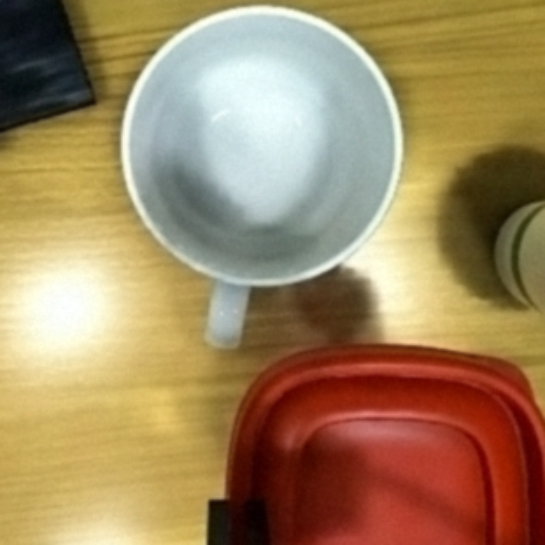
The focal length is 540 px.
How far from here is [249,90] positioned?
0.957 ft

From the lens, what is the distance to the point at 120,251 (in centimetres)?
30.9

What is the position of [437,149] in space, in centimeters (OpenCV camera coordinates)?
(9.5, -7.4, 31.7)

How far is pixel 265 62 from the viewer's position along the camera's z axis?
0.905 ft

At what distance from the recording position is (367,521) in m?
0.212

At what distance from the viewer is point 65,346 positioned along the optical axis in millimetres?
314

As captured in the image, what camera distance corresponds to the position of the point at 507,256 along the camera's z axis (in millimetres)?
310

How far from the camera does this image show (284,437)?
0.204 metres

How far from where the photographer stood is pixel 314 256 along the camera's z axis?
24.8cm

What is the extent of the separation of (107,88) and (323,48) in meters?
0.135

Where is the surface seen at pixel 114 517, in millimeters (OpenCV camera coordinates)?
(-91, 132, 330)

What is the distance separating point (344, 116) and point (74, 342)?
199 mm

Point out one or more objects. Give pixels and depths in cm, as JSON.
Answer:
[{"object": "mug", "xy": [290, 95], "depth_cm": 29.3}]
